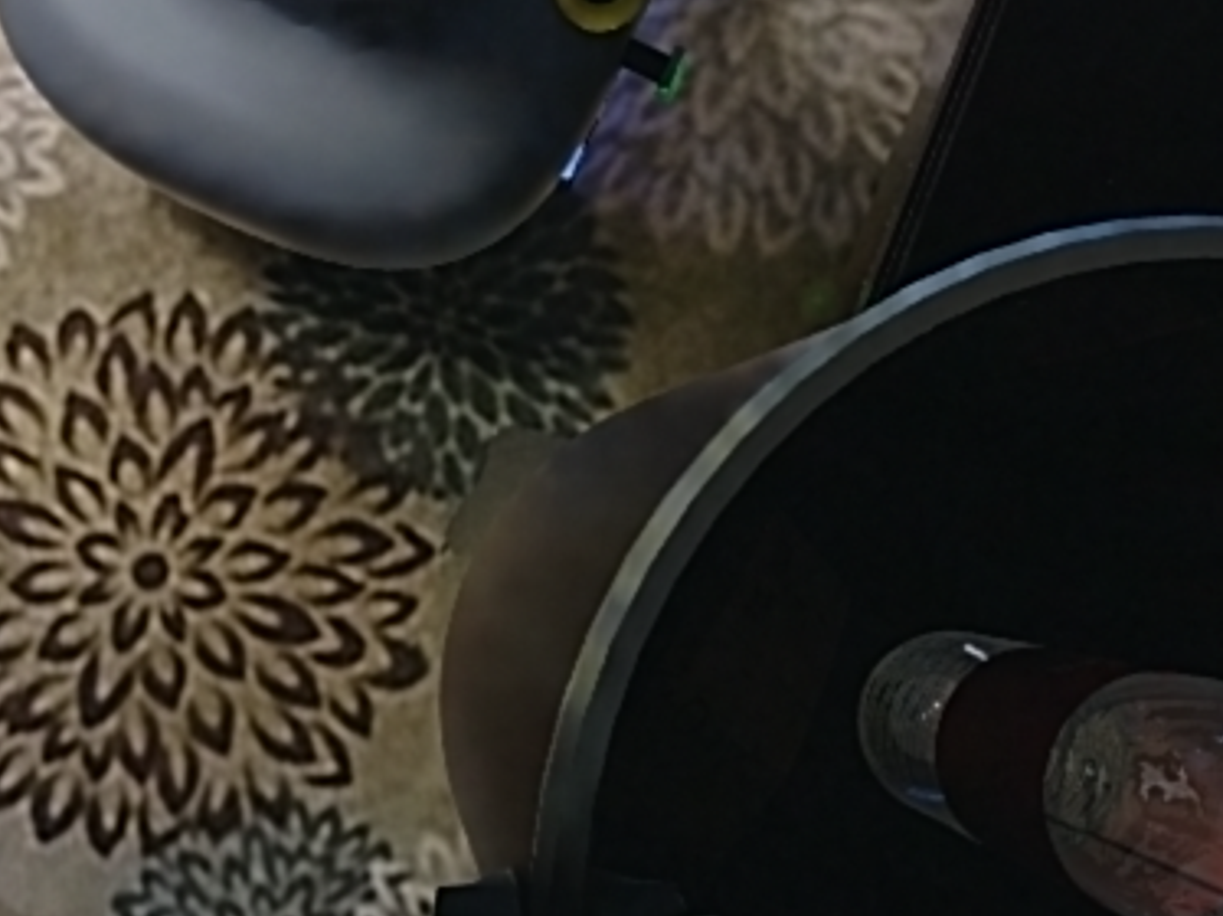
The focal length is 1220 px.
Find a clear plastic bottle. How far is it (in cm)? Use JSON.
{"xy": [1116, 812], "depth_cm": 27.5}
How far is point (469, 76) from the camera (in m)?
0.99
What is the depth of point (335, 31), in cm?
98.1
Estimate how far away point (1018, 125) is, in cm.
118.4
